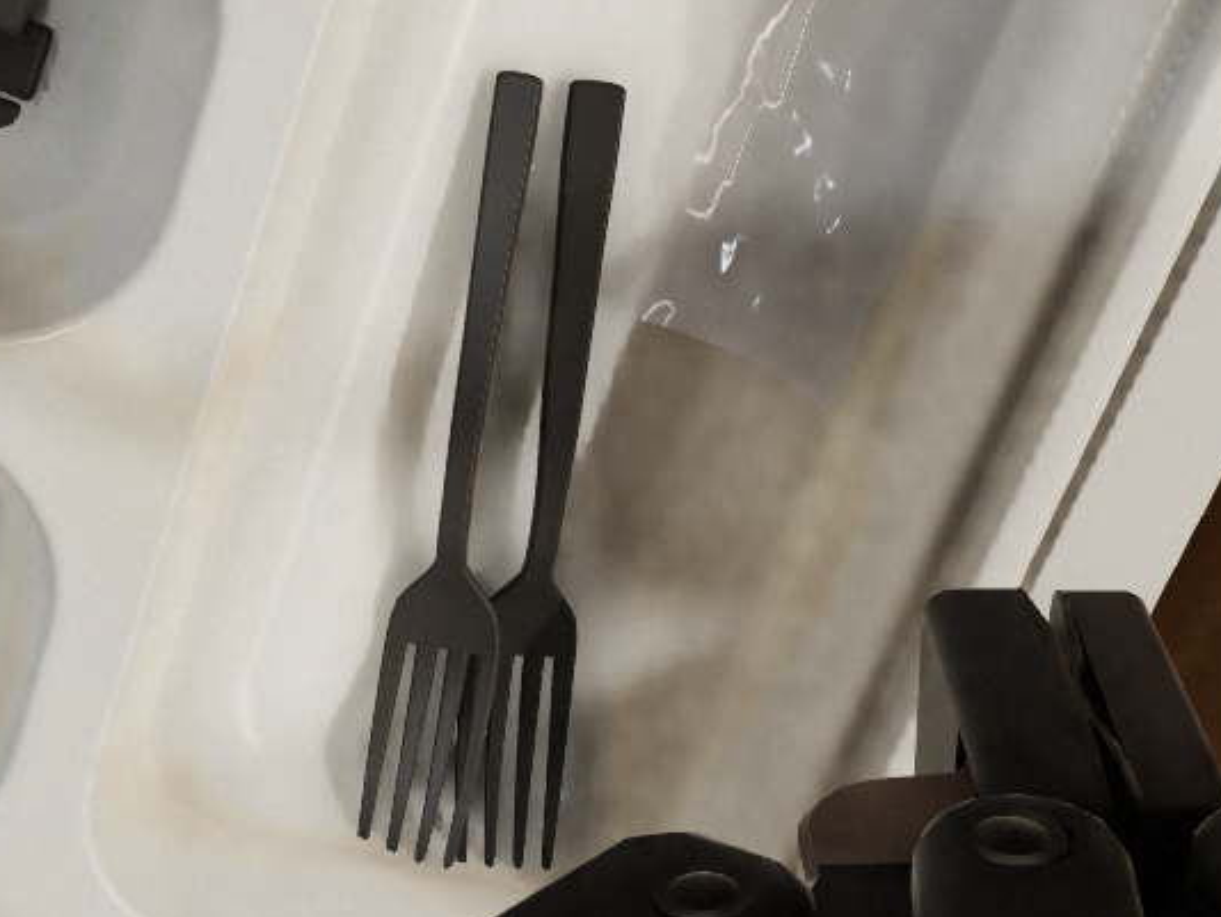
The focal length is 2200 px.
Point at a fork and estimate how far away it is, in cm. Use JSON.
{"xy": [593, 145], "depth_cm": 26.5}
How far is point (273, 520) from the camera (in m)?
0.280
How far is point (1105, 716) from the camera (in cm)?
14.7
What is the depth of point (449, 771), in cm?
30.4
